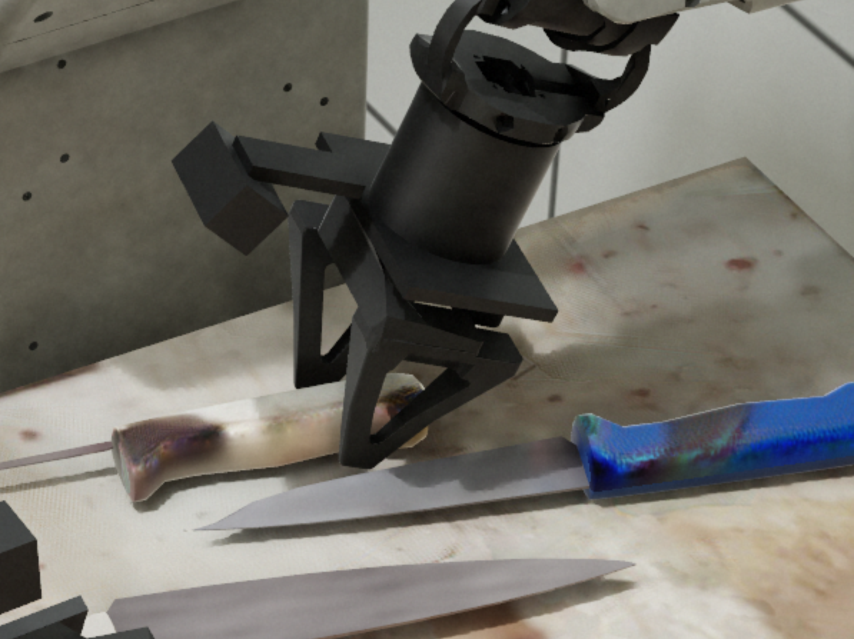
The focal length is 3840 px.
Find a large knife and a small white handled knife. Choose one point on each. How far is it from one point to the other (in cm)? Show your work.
Large knife: at (342, 612), depth ≈ 142.0 cm
Small white handled knife: at (229, 431), depth ≈ 148.2 cm
Gap in the image plane ≈ 8.0 cm
Depth gap = 148.2 - 142.0 = 6.2 cm
Distance = sqrt(gap in the image plane^2 + depth gap^2) = sqrt(8.0^2 + 6.2^2) = 10.1 cm
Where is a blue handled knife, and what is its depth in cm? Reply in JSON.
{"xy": [708, 433], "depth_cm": 147.6}
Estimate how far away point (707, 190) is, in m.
1.641
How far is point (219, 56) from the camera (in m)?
1.532
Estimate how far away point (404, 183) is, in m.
1.426
